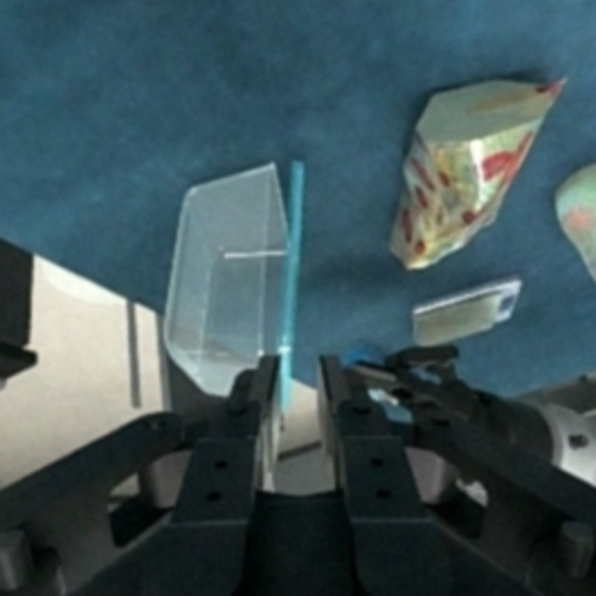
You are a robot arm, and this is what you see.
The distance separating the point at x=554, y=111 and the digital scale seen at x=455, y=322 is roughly 27.8 cm.
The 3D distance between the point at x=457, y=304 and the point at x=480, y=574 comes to 46.6 cm.
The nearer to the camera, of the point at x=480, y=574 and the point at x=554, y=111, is the point at x=480, y=574.
